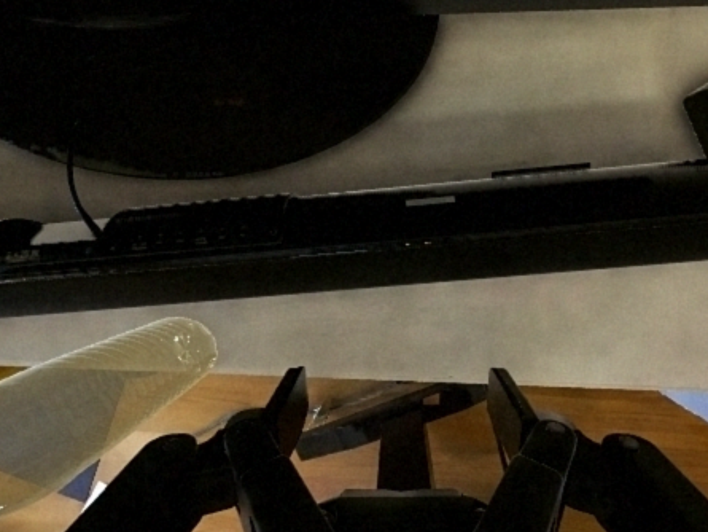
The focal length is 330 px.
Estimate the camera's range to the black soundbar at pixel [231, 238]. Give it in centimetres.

21.2 centimetres.

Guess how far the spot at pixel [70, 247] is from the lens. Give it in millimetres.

229 millimetres.

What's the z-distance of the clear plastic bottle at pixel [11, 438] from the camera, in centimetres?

16.2 centimetres.

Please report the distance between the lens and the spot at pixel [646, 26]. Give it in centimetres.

23.4 centimetres.

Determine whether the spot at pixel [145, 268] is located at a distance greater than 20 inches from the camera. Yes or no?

No.

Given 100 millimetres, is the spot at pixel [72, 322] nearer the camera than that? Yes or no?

No.

